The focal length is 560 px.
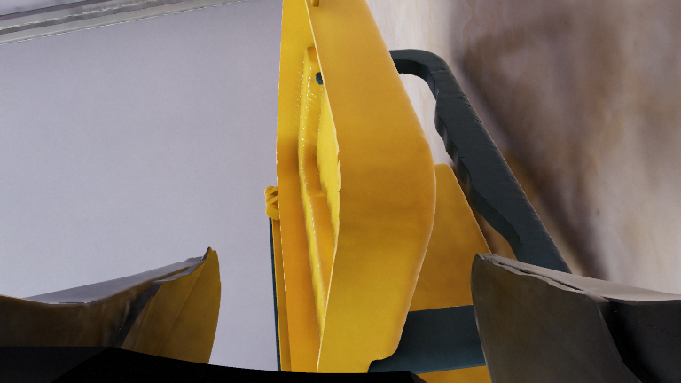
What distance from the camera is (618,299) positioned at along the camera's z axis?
0.073 meters

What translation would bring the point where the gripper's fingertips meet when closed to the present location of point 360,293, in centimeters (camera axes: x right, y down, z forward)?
(0.4, 1.5, 1.5)

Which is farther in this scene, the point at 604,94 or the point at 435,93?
the point at 435,93

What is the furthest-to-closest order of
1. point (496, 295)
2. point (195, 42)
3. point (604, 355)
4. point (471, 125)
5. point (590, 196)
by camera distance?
point (195, 42) > point (471, 125) > point (590, 196) > point (496, 295) > point (604, 355)

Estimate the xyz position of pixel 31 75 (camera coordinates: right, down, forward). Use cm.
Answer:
(-46.9, -17.6, 84.6)

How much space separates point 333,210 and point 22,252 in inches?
31.23

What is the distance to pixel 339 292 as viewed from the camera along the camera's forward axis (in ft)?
0.481

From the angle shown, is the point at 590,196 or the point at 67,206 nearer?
the point at 590,196

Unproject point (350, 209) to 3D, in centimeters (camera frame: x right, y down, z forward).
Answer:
(0.2, 0.4, 13.2)

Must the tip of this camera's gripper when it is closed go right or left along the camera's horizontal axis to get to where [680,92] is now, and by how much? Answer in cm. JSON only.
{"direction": "right", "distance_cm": 8.0}

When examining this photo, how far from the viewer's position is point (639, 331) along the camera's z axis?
6.8 cm

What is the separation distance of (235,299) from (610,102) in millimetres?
829

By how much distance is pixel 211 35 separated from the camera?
851mm

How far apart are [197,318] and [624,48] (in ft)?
0.432

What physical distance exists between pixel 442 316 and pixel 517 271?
8.2 centimetres

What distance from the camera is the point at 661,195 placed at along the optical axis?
149 mm

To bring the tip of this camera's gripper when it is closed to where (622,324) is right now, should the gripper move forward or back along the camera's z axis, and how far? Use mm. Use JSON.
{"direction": "back", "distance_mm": 62}

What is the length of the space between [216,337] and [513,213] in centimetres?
80.1

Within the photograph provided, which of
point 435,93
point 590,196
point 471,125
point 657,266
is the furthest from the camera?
point 435,93

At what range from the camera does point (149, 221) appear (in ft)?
2.941

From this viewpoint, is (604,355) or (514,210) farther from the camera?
(514,210)

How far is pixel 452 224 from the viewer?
0.339 meters

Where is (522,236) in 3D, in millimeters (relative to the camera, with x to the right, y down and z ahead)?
(70, 17, 214)

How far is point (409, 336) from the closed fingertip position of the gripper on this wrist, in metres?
0.060

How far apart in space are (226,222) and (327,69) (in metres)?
0.769

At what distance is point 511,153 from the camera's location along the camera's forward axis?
0.261 m

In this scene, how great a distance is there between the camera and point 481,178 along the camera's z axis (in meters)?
0.241
